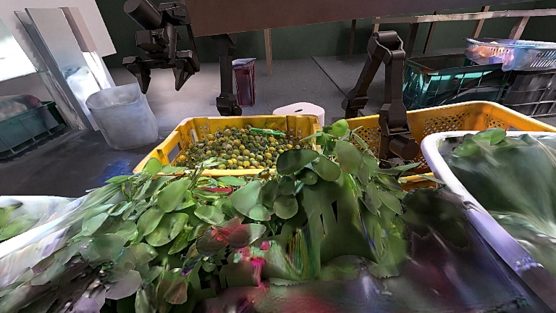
Guess how far the point at (x=481, y=188) is from the lens. Answer in millimeters. Just the number.
Answer:
344
For this image, determine the depth of the white plastic basket located at (x=542, y=282). Answer in millimeters. Just the number.
Answer:
201
What is the depth value of the point at (x=40, y=184) (millimeters)? Just the number.
Answer:
1043
Can you see whether the point at (x=203, y=217) or the point at (x=142, y=209) is farther from the camera?
Answer:
point at (x=142, y=209)
For this image, is the camera closer to the point at (x=17, y=172) or not, when compared with the point at (x=40, y=311)? (yes/no)
Answer:
no
what depth is the point at (x=17, y=283) at
Answer in millimeters. Just the number.
Answer:
213
Could you tell me how far apart the white plastic basket located at (x=542, y=282) and the point at (x=17, y=283) really are (millimeters)? Just the number.
Answer:
500
